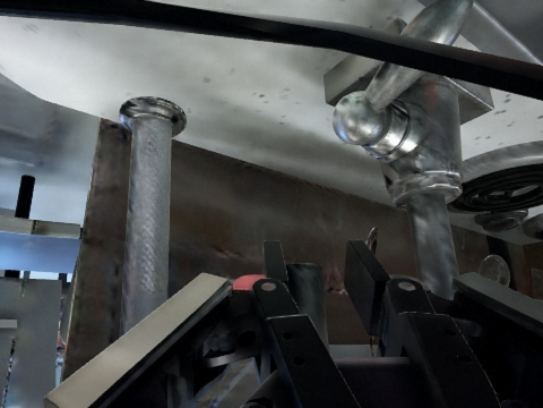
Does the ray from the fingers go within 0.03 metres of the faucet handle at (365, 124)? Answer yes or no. no
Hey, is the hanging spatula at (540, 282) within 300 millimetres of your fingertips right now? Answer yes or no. no
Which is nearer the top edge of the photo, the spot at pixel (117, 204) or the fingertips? the spot at pixel (117, 204)
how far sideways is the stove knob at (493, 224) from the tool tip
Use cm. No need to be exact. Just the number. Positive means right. +26
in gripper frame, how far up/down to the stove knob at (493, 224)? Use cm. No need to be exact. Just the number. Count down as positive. +10
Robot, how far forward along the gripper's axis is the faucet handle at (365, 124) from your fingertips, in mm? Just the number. 40
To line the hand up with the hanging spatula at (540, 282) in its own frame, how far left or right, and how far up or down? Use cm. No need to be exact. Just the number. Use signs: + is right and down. [+31, +15]
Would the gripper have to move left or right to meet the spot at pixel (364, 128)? right
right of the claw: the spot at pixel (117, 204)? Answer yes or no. no
